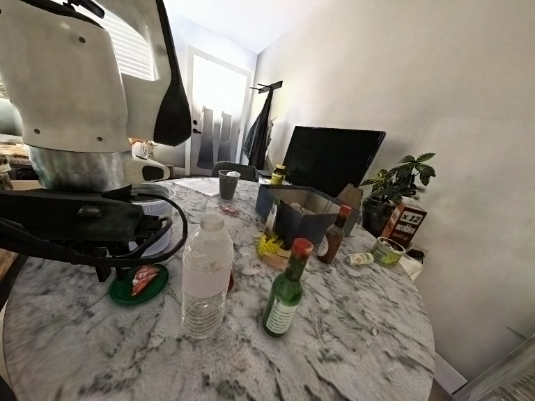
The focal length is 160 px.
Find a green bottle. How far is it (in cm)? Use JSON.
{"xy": [285, 301], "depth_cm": 22.4}
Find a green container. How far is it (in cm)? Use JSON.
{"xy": [383, 248], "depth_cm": 51.2}
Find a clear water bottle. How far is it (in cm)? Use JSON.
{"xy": [212, 281], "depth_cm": 19.3}
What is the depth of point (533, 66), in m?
0.654
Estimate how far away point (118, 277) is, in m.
0.273
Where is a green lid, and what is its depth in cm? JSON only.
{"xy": [121, 289], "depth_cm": 27.2}
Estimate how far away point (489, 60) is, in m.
0.748
